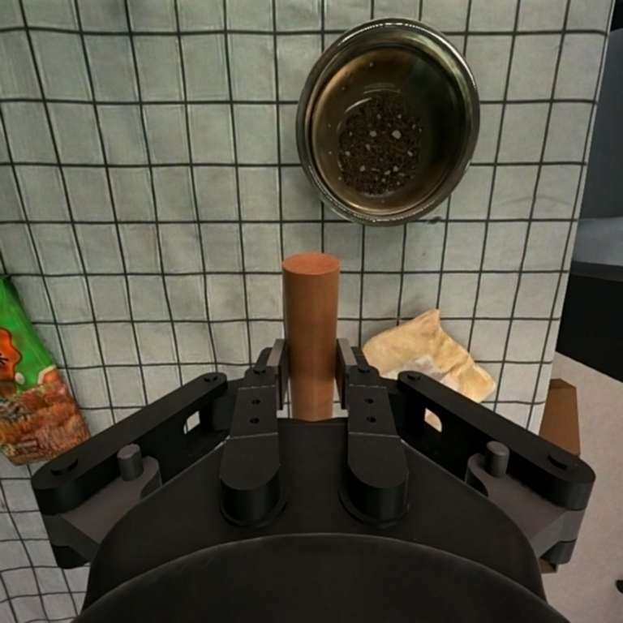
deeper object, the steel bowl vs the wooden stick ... steel bowl
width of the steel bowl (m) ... 0.133
